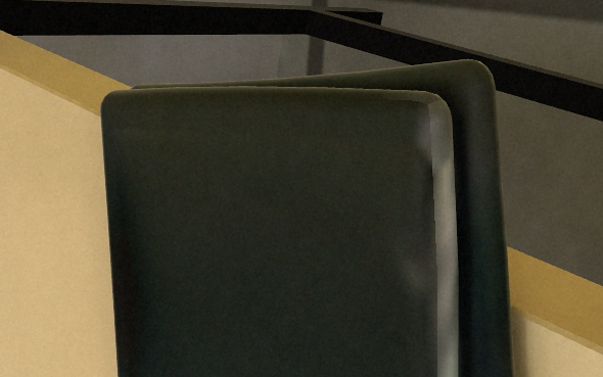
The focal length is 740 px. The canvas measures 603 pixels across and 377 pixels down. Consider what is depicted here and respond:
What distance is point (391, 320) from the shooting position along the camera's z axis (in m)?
0.115

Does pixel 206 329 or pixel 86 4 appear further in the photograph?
pixel 86 4

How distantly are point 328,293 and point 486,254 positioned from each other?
27mm

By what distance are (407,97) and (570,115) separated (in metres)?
0.825

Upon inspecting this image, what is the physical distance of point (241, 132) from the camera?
13.0 cm

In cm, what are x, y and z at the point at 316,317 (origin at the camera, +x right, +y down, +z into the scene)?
(0.3, 2.2, 12.6)

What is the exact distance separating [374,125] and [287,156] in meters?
0.019

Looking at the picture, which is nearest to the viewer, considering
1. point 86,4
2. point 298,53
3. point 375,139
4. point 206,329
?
point 375,139

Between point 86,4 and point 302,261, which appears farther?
point 86,4

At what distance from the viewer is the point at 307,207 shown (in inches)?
4.84

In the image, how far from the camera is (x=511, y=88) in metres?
0.745

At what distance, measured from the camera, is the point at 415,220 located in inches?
4.29

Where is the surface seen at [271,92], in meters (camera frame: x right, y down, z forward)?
(-0.005, -0.016, 0.126)

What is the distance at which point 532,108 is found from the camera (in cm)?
89.9

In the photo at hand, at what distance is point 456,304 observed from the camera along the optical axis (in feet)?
0.370

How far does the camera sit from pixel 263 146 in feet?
0.418

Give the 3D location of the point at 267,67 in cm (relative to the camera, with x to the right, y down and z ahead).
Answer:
(-5.3, -18.8, 115.0)

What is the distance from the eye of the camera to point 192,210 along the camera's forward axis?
143 mm

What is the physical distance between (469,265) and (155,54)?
0.914 metres

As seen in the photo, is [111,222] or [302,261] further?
[111,222]

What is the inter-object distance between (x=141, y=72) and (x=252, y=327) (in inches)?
34.59

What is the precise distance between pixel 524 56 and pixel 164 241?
823 mm

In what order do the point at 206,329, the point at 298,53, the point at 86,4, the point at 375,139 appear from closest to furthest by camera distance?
the point at 375,139
the point at 206,329
the point at 86,4
the point at 298,53
